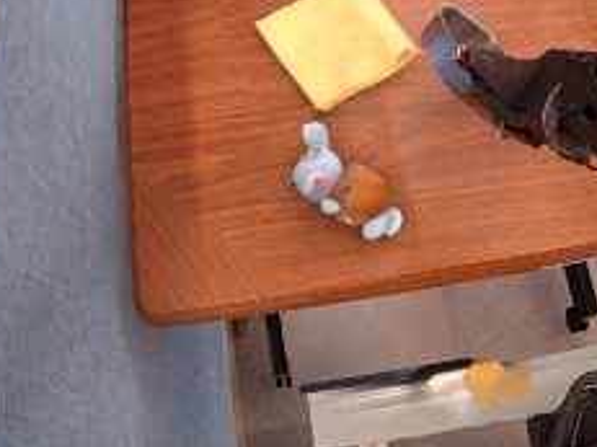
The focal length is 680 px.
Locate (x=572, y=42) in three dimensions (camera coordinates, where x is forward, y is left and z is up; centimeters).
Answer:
(54.9, -24.1, 15.9)

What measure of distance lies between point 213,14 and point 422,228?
26.3cm

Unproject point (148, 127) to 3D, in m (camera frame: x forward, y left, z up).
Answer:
(0.538, 0.122, 0.078)

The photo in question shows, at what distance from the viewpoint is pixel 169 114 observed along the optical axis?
1.775ft

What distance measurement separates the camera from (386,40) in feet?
1.783

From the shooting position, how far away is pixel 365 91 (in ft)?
1.770

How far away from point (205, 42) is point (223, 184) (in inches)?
5.34

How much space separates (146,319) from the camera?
1.606 ft

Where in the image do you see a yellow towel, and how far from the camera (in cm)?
(329, 40), 55.2 cm

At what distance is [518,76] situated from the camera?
36.2cm

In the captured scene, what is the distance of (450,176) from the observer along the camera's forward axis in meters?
0.511

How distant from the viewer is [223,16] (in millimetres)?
573

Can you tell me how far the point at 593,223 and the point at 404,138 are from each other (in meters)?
0.163

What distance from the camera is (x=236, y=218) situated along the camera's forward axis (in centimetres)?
50.7
